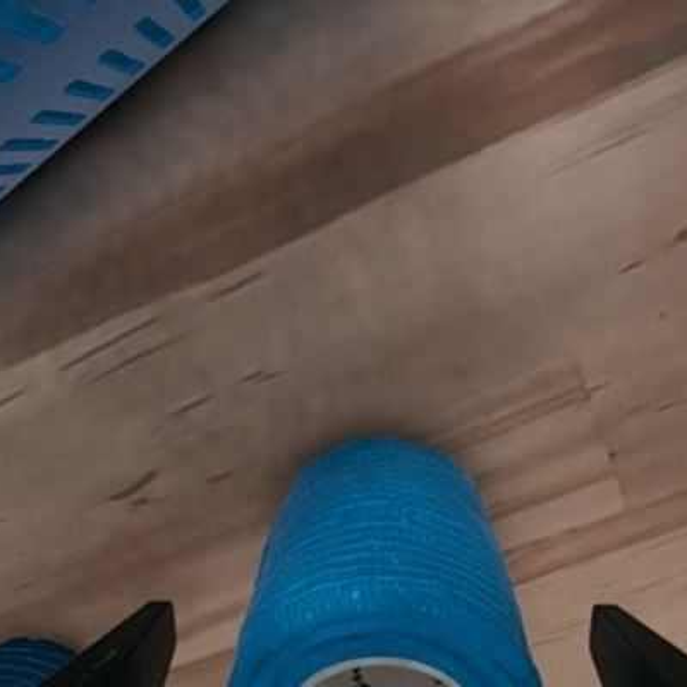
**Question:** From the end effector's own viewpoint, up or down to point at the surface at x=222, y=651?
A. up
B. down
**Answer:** B. down

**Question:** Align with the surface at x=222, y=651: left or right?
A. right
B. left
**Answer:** B. left

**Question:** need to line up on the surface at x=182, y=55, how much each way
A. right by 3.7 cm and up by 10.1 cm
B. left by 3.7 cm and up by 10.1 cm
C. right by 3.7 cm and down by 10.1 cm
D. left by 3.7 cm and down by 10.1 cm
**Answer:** B. left by 3.7 cm and up by 10.1 cm

